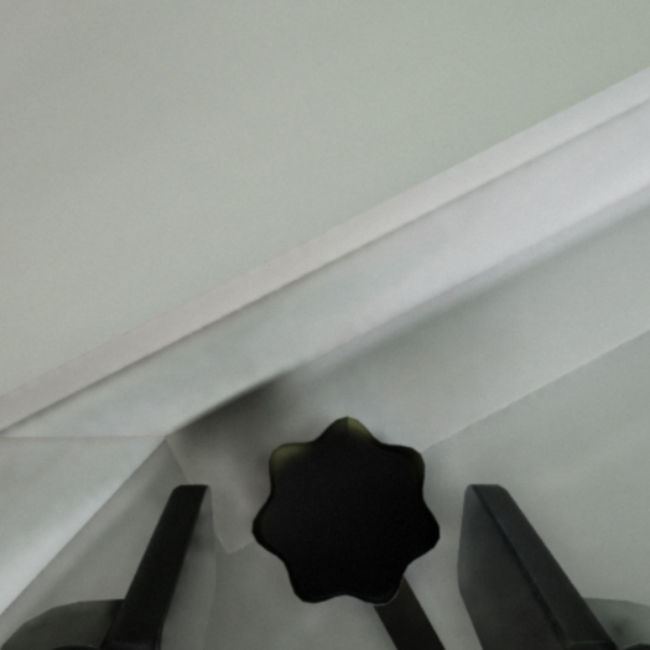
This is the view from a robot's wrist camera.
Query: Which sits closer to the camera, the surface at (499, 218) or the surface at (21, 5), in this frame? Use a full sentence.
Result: Of the surface at (499, 218) and the surface at (21, 5), the camera is closer to the surface at (499, 218).
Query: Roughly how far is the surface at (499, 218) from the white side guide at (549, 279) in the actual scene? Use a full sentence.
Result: A straight line from the surface at (499, 218) to the white side guide at (549, 279) would be 4.9 centimetres long.
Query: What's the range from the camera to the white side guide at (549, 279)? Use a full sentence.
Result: Looking through the camera, the white side guide at (549, 279) is about 11.3 centimetres away.
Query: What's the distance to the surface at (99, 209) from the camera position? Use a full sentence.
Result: Along the camera's viewing axis, the surface at (99, 209) is 9.8 centimetres out.
